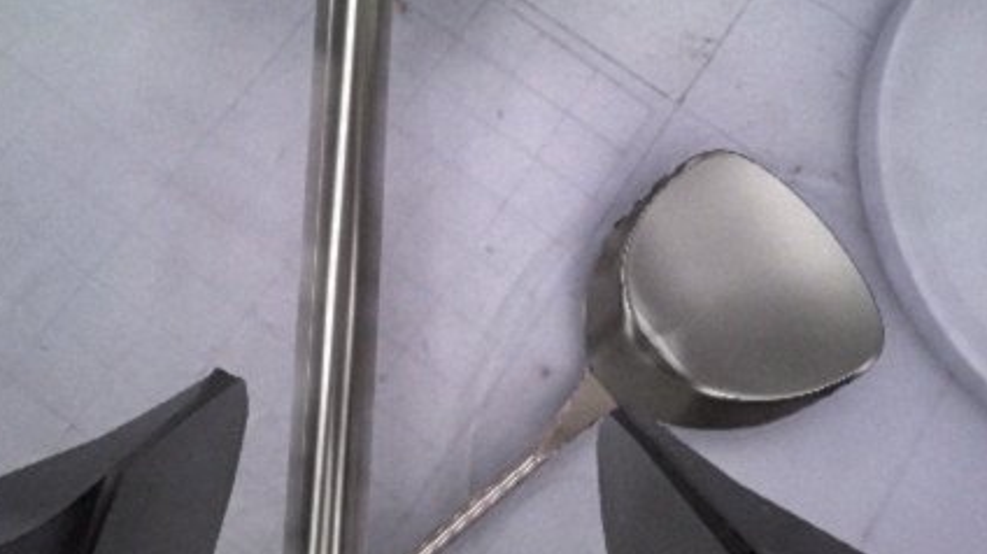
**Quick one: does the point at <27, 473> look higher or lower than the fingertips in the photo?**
Lower.

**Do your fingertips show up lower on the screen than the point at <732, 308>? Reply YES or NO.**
YES.

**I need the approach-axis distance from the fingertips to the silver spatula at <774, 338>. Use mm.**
81 mm.

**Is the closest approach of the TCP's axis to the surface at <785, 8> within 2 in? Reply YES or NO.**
NO.

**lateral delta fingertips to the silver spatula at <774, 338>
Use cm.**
Right by 10.4 cm.

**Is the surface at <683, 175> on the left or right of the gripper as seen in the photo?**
Right.

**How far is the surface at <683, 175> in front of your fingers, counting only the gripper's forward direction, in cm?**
11.4 cm.

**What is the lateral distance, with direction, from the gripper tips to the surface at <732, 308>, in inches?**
Right by 3.6 in.

